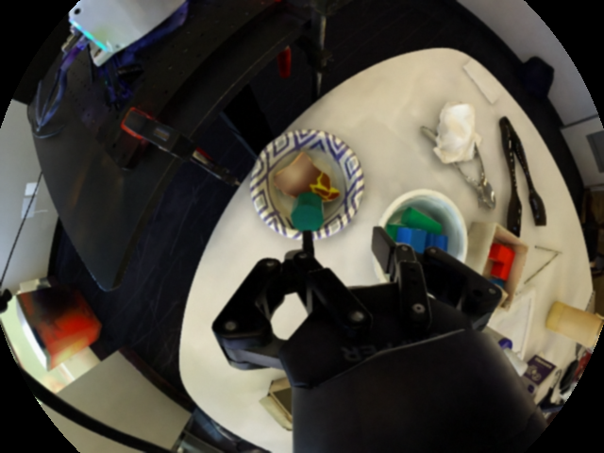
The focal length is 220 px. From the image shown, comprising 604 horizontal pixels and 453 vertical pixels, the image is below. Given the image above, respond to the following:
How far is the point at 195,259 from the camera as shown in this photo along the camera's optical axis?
108.0 centimetres

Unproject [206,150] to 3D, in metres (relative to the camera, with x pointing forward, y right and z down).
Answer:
(1.062, -0.521, -0.413)

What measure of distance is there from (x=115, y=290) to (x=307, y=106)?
5.668 feet

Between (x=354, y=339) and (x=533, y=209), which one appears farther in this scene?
(x=533, y=209)

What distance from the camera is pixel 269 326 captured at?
78mm

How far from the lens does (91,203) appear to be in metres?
0.176

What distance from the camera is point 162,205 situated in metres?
1.074

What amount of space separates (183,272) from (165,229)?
0.263 metres

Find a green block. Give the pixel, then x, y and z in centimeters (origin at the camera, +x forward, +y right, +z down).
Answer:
[300,216], at (26.6, -0.2, -1.2)

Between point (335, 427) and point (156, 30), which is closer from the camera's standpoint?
point (335, 427)

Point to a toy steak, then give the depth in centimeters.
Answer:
(299, 168), 29.6 centimeters

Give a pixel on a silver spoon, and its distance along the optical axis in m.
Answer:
[488, 196], 0.306 m

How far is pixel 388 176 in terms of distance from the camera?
0.314 meters

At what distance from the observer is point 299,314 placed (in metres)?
0.322

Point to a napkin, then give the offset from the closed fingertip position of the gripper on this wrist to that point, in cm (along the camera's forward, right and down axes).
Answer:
(462, 120), offset (9.4, 23.8, -18.6)

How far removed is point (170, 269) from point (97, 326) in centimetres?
99.2

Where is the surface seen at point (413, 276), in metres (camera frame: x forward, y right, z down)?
(0.091, 0.052, 0.024)

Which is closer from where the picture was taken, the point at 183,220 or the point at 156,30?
the point at 156,30

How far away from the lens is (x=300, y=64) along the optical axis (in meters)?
1.040

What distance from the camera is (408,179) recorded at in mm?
314

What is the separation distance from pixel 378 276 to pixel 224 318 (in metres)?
0.221
